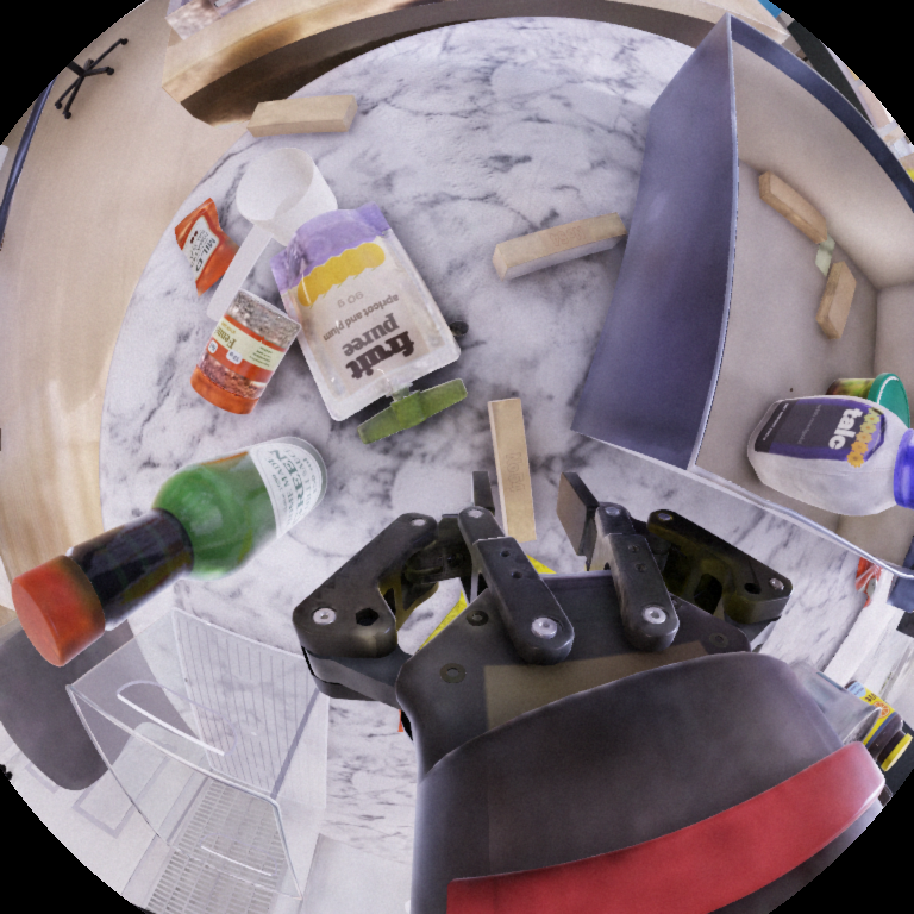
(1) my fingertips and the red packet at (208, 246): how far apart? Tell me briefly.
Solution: My estimate: 24.3 cm.
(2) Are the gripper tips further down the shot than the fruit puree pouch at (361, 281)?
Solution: Yep.
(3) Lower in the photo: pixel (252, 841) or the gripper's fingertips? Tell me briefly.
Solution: In the photo, pixel (252, 841) appears lower than the gripper's fingertips.
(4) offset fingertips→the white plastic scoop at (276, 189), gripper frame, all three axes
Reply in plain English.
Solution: 14.0 cm left, 16.7 cm up and 6.8 cm forward to reach the white plastic scoop.
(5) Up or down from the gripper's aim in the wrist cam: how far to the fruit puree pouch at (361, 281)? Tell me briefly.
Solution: Nudge it 9.6 cm up.
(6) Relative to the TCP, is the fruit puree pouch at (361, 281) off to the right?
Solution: Nope
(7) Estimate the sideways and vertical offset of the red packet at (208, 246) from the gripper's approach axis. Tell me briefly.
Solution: Move the gripper 19.0 cm left and 13.7 cm up.
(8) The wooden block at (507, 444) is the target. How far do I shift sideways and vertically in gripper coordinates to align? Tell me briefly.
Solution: Move 0.4 cm left and 1.3 cm up.
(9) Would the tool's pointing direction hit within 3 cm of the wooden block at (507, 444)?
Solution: Yep
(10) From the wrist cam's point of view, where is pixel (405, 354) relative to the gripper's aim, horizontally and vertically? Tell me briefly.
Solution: I'd say 5.6 cm left and 5.7 cm up.
